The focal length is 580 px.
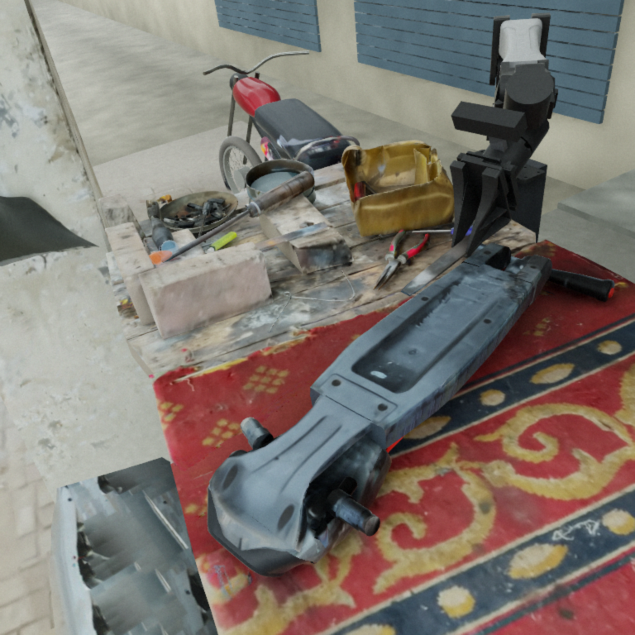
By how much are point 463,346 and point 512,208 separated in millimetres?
223

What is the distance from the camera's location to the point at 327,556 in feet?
2.030

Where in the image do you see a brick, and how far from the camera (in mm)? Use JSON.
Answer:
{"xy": [193, 301], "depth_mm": 953}

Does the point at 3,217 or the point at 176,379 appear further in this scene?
the point at 3,217

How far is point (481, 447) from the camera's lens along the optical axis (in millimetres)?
719

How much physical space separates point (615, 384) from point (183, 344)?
64.1 centimetres

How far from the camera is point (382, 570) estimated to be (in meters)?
0.600

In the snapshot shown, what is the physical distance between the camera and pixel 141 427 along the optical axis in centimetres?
162.9

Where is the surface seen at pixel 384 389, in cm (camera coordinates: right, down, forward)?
(7.8, 8.4, 68.1)

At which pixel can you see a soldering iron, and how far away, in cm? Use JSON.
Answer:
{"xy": [273, 201], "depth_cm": 114.7}

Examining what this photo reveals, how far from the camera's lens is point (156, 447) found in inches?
66.32

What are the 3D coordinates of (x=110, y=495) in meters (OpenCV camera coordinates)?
(-0.392, 0.337, 1.105)

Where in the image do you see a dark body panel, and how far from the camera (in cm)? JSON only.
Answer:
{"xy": [18, 241], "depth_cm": 103.3}

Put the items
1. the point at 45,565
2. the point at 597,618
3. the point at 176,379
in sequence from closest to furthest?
the point at 597,618
the point at 176,379
the point at 45,565

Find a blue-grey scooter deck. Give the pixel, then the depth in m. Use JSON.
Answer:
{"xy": [312, 494], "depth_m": 0.611}

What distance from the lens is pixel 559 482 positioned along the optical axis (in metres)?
0.666

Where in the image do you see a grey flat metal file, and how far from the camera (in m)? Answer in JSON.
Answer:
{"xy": [460, 250], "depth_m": 0.814}

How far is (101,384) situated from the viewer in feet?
4.959

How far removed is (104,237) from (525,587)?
1106 mm

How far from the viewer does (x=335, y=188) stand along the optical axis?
138.1 cm

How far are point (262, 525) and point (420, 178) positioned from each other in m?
0.896

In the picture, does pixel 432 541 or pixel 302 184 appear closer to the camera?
pixel 432 541

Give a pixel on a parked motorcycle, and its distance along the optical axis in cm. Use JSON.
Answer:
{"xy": [318, 147], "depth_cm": 262.8}
